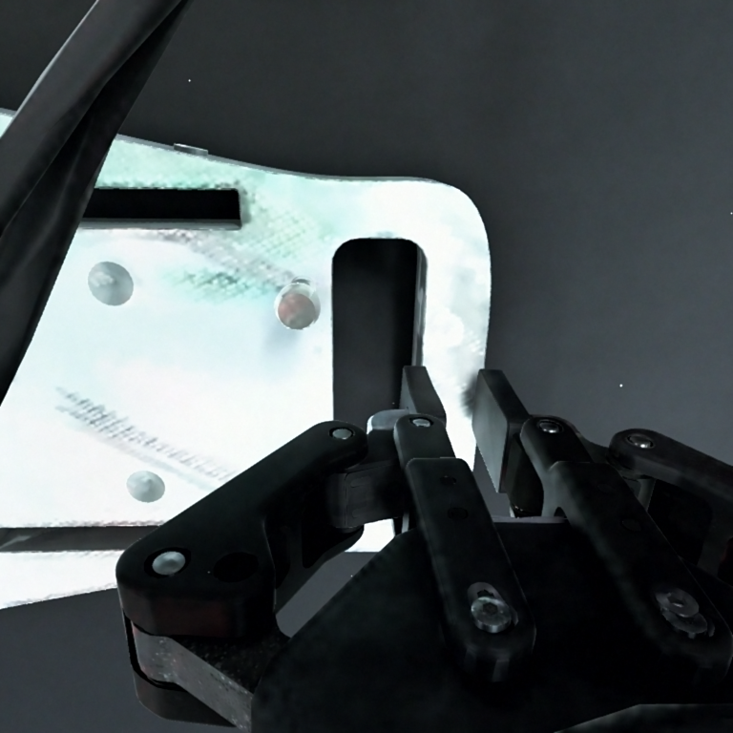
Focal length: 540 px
Relative to the camera, is point (379, 595) nearer than point (501, 421)?

yes

In this picture, how far from the camera is point (254, 659)? [cm] A rough figure will do.

7

What's the distance to point (91, 527) from the camera position? [cm] A rough figure will do.

20

Depth to point (474, 19), please. [cm] A rough figure will do.

15

